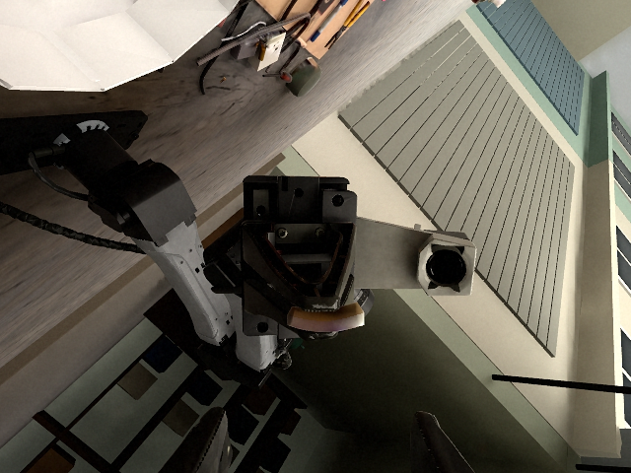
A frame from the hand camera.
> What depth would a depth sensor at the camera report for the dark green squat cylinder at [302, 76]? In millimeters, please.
approximately 857 millimetres
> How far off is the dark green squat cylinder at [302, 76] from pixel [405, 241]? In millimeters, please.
approximately 773 millimetres
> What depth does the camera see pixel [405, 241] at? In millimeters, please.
approximately 208 millimetres
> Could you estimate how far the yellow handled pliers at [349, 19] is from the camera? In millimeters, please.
approximately 825 millimetres
